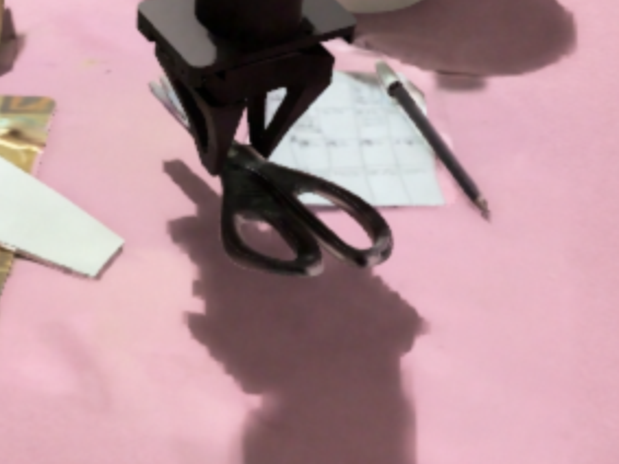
> For this photo, is the black pen @ (403, 95) or the black scissors @ (272, 182) closer to the camera? Answer in JSON.
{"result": "black scissors"}
> depth of pixel (403, 184)
Answer in centimeters. Round it. Answer in JSON.
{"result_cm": 90}
> Please report the distance between the lens and pixel (208, 99). Answer in centimeters. Round it. Answer in JSON.
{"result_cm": 76}
> depth check: pixel (219, 82) beyond pixel (434, 163)? Answer in JSON.
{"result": false}
> depth of pixel (375, 1)
Answer in centimeters. Round it. Answer in JSON.
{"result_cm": 108}
